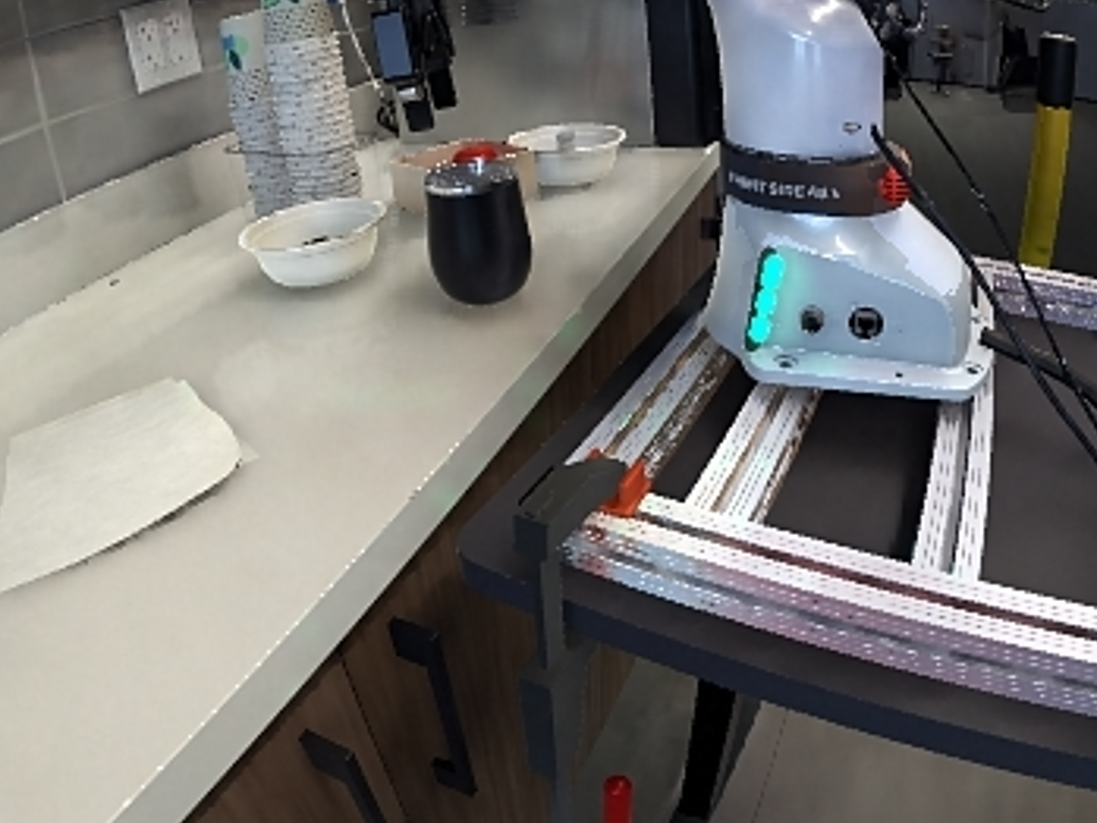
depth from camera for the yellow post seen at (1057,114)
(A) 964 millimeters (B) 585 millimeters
(A)
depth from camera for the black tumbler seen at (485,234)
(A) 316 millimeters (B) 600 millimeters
(B)
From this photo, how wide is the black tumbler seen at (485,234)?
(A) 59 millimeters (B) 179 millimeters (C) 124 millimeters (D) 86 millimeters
(D)
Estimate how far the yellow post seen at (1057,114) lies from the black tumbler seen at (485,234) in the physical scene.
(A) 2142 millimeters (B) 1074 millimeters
(B)
